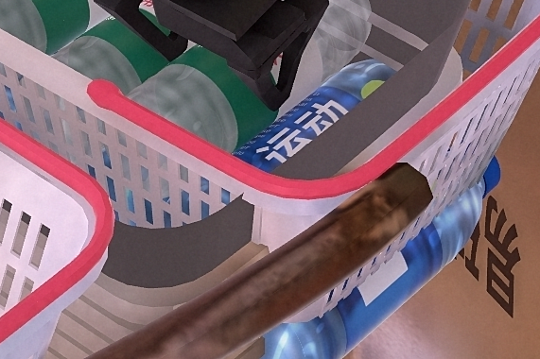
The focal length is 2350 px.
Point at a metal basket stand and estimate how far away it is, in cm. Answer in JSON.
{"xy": [256, 290], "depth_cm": 111.6}
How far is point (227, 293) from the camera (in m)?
1.11
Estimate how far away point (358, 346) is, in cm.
179.7
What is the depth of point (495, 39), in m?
1.41
